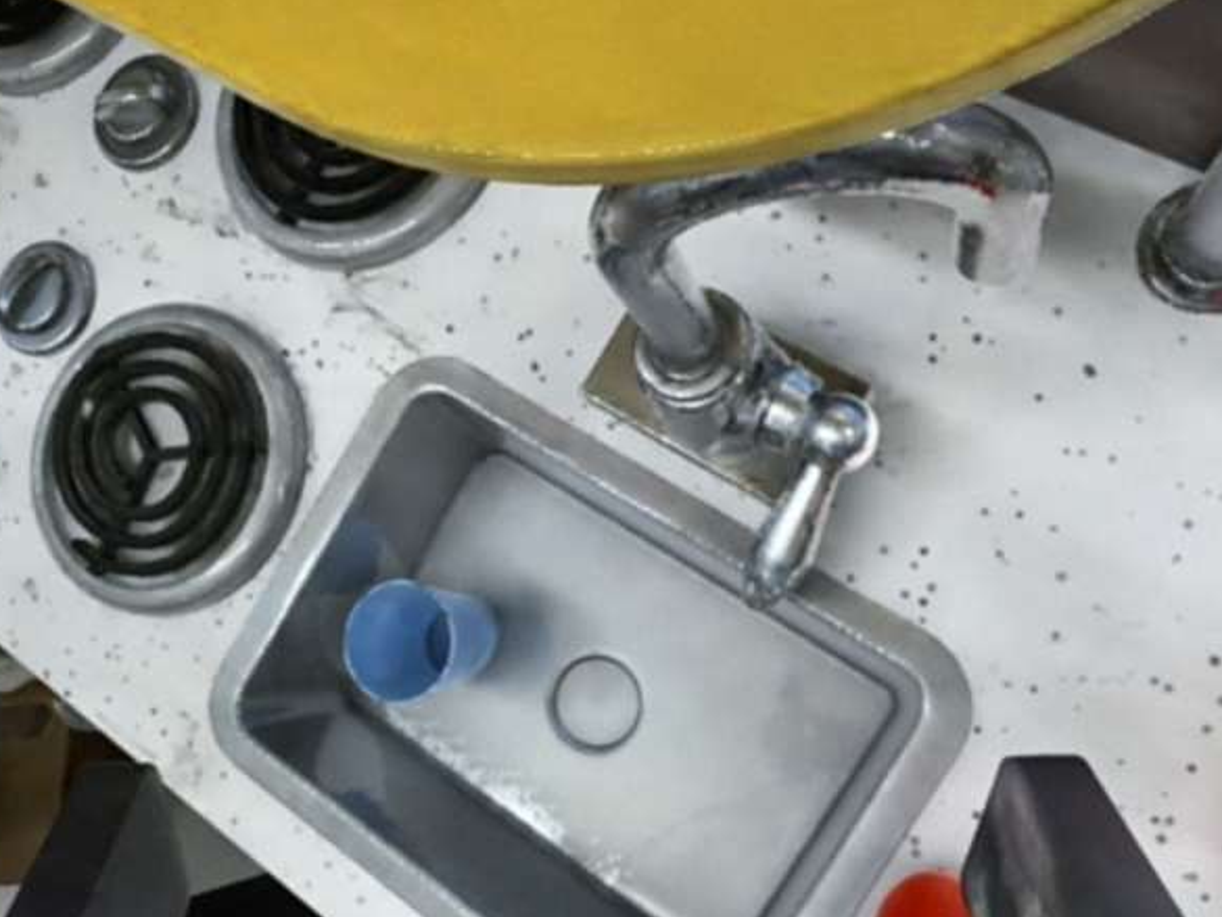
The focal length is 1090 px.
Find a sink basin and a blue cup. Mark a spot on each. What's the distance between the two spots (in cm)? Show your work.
Sink basin: pixel (698, 907), depth ≈ 44.3 cm
Blue cup: pixel (410, 629), depth ≈ 47.8 cm
Gap in the image plane ≈ 16.3 cm
Depth gap = 47.8 - 44.3 = 3.5 cm
Total distance = √(gap in the image plane² + depth gap²) = √(16.3² + 3.5²) = 16.7 cm
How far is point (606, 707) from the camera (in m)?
0.466
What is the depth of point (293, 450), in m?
0.440
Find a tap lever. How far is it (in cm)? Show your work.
Location: (826, 431)
Edge pixels: (741, 574), (840, 392)
Apparent size = √((840 - 741)² + (574 - 392)²) = 207 px
True size ≈ 6.6 cm
Distance from the camera = focal length · true size / apparent size = 1090 · 6.6 / 207 = 34.8 cm
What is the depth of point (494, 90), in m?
0.159
